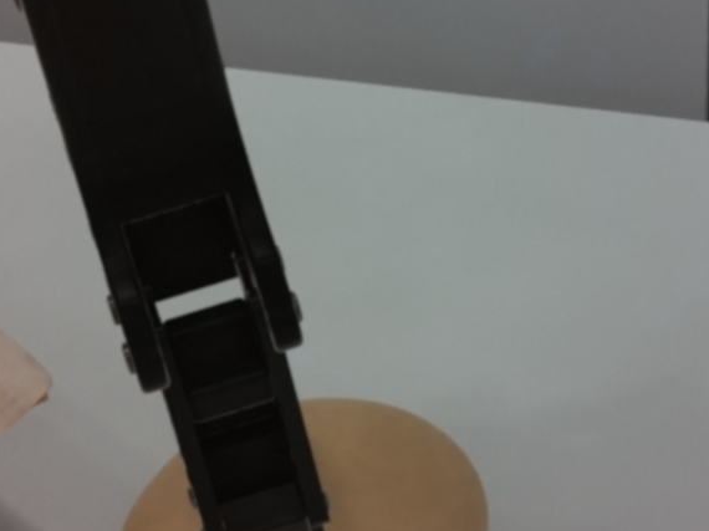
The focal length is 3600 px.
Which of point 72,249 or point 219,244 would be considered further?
point 72,249

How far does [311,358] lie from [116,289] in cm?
25.6

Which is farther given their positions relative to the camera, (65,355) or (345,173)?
(345,173)

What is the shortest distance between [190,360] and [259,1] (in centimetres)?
37.1

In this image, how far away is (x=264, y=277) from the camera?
491 mm

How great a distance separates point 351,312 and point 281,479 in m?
0.23

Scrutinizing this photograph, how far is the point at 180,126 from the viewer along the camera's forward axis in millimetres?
489

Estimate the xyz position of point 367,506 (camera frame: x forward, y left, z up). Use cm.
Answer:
(61.9, -0.2, -4.2)

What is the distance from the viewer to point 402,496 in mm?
622

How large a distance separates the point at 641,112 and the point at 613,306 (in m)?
0.11

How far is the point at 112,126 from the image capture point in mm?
486

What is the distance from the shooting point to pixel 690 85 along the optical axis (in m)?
0.85

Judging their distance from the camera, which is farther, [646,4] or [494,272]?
[646,4]

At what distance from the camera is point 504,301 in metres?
0.76

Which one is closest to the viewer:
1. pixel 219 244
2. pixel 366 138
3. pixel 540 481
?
pixel 219 244

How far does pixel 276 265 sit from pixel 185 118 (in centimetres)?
2.4

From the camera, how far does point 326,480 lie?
62.0 cm

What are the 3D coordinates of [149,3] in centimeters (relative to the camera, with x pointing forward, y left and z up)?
(46.8, 2.7, 3.4)

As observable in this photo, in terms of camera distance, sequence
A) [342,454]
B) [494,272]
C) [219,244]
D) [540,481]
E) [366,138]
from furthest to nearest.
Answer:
[366,138]
[494,272]
[540,481]
[342,454]
[219,244]

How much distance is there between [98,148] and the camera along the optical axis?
1.601 feet

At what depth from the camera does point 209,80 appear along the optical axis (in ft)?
1.59

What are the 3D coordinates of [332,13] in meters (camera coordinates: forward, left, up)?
(0.870, 0.005, 0.061)

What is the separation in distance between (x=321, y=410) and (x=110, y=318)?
0.13 meters
